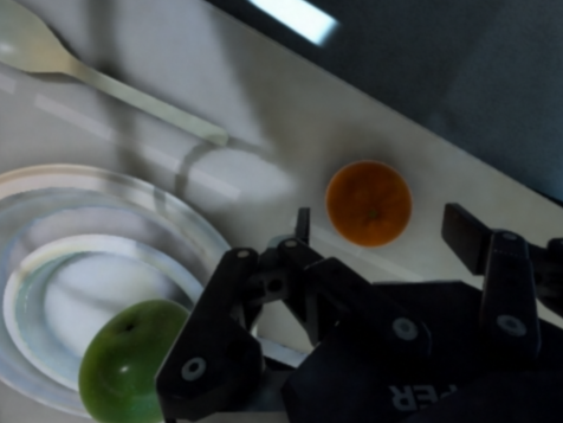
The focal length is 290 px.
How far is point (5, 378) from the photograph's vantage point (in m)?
0.263

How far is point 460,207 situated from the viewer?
140 mm

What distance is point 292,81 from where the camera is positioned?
172 millimetres

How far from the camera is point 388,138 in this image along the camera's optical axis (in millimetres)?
179

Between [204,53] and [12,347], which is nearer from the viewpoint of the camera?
[204,53]

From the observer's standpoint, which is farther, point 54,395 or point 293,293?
point 54,395

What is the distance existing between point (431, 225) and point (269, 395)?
0.173m

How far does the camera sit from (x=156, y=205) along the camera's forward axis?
0.628 ft

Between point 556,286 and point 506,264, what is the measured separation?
0.038 m

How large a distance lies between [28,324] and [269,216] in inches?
7.75

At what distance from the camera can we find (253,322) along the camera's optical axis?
0.378 ft

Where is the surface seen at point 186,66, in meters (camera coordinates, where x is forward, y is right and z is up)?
(0.176, -0.055, 0.089)

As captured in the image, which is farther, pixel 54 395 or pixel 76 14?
pixel 54 395

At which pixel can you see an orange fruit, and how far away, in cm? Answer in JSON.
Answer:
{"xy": [369, 202], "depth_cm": 15.3}

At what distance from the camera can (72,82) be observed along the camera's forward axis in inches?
7.38

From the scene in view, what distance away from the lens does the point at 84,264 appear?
235 millimetres

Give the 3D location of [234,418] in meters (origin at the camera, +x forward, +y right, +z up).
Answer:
(0.071, -0.009, -0.046)

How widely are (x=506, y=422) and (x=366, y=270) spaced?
19.1 cm
